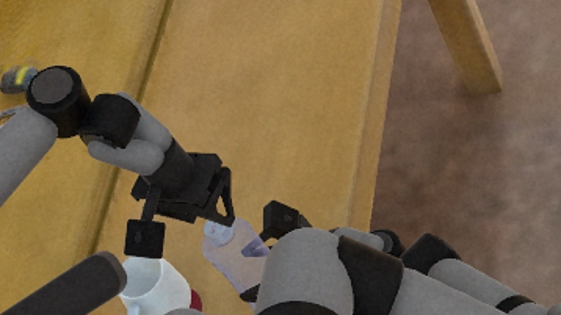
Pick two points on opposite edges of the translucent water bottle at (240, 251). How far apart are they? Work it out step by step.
Physical size ~ 6.7 cm
Edges: (218, 270), (259, 237)
Size in the image = sqrt((259 - 218)**2 + (270 - 237)**2) = 53 px
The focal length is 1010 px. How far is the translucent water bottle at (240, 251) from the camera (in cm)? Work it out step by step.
Distance from the camera = focal length * physical size / size in the image = 1010 * 6.7 / 53 = 127.7 cm
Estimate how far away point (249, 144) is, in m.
1.634
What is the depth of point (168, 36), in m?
1.898
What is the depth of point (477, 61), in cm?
233.3
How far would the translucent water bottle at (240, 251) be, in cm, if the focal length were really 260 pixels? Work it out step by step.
Distance from the camera = focal length * physical size / size in the image = 260 * 6.7 / 53 = 32.9 cm
